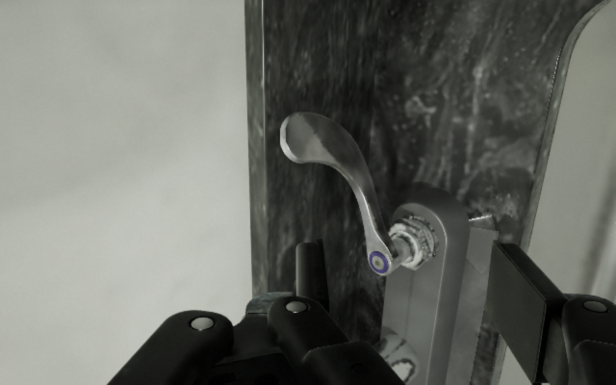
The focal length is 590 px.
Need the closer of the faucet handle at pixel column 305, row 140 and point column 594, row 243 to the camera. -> The faucet handle at pixel column 305, row 140
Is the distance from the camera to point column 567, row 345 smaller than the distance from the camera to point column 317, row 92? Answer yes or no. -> Yes
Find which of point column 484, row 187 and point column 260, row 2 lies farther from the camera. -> Point column 484, row 187
